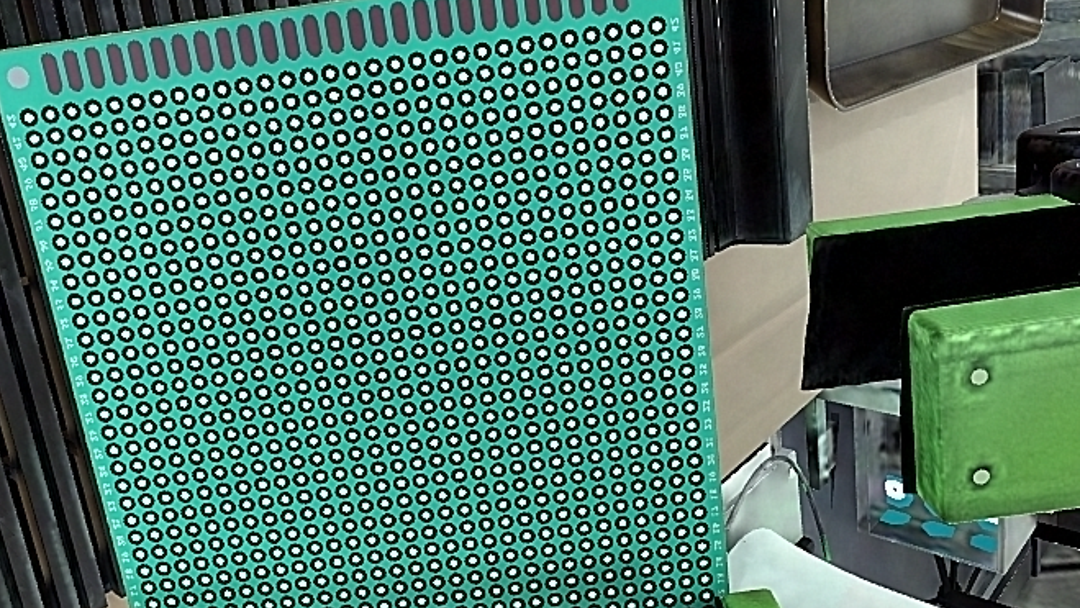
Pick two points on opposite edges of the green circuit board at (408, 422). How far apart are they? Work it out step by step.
True span ≈ 8.0 cm
Edges: (93, 469), (712, 378)
Span in the image = √((712 − 93)² + (469 − 378)²) = 626 px
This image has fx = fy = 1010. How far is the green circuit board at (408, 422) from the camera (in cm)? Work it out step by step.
Distance = focal length × true span / span in the image = 1010 × 8.0 / 626 = 12.9 cm
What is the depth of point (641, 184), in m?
0.122
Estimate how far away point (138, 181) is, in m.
0.120
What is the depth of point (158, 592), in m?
0.135
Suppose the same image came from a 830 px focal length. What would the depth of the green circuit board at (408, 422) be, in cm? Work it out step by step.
Distance = focal length × true span / span in the image = 830 × 8.0 / 626 = 10.6 cm
